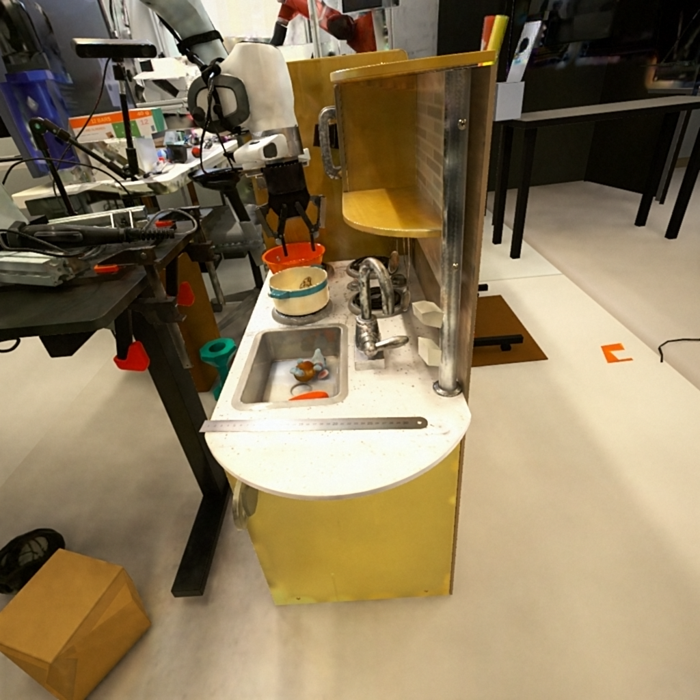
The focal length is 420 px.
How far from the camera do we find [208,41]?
2.454 ft

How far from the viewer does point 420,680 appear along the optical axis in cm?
80.1

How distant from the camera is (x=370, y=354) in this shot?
671 mm

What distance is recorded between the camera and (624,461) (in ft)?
3.899

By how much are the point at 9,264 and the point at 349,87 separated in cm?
60.5

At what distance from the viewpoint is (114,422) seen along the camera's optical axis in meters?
1.543

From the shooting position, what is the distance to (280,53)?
68.6 centimetres

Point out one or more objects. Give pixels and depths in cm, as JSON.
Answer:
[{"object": "faucet", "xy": [383, 273], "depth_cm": 58.9}, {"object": "metal ruler", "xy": [271, 426], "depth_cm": 60.5}, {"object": "cream container", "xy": [283, 282], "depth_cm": 91.5}, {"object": "brown box", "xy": [50, 638], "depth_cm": 75.7}]

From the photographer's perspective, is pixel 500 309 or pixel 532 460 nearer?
pixel 532 460

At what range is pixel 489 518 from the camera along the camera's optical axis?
3.529 ft

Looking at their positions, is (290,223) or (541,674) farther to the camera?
(290,223)

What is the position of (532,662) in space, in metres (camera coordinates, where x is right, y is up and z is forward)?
(0.355, -0.607, 0.809)

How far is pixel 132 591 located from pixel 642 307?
2172 millimetres

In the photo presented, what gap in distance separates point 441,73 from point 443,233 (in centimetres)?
18.5

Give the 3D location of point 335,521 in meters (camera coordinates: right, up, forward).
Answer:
(-0.027, -0.320, 0.778)

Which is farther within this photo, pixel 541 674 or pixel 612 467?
pixel 612 467

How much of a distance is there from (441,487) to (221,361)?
101.7 centimetres

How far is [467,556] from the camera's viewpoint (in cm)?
99.6
